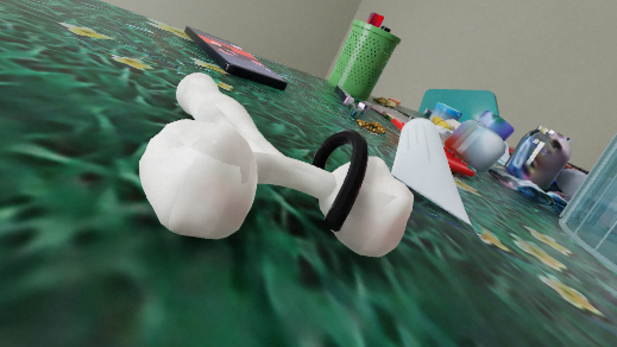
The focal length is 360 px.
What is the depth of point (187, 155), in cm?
8.6
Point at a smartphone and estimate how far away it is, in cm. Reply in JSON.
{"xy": [266, 76], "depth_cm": 35.0}
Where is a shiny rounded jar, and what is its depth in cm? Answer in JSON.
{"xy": [536, 166], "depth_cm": 48.1}
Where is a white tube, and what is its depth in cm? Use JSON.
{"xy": [423, 177], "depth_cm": 23.0}
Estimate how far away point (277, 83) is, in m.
0.36
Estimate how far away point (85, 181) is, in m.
0.10
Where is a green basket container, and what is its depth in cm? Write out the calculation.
Location: (345, 76)
Edges: (342, 50), (382, 70)
Size in pixels = sqrt((382 - 342)^2 + (70 - 50)^2) = 45 px
True size: about 7.1 cm
Depth = focal length * true size / size in pixels = 360 * 7.1 / 45 = 56.8 cm
